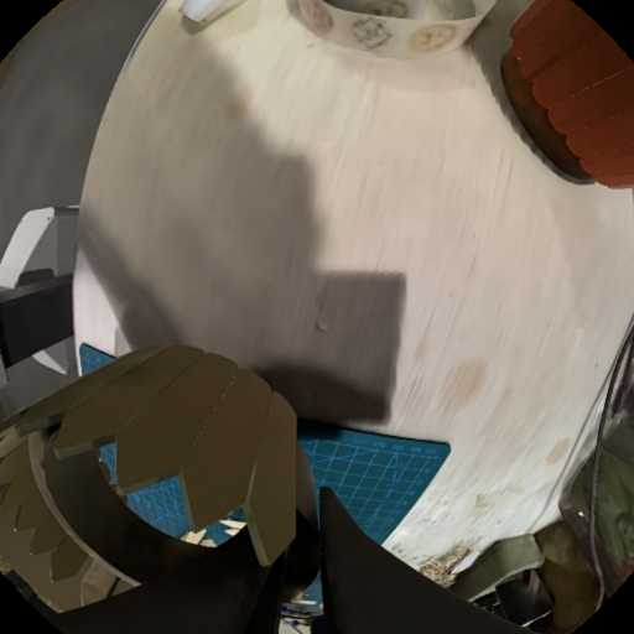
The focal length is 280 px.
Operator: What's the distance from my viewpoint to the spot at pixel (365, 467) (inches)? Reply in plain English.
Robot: Somewhere near 5.3 in.
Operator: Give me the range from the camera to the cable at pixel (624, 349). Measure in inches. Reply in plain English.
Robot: It's 4.1 in away.
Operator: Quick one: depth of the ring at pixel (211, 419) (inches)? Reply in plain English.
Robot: It's 2.0 in away.
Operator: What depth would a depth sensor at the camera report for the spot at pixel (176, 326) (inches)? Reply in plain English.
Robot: About 4.8 in.
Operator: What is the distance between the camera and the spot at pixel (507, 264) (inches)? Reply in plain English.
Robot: Estimated at 4.1 in.
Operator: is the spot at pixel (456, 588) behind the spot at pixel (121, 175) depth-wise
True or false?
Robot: true
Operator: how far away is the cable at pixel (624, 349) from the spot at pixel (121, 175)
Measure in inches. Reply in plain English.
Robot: My estimate is 12.5 in.
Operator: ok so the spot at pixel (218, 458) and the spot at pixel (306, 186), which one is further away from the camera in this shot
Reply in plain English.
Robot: Farther: the spot at pixel (306, 186)
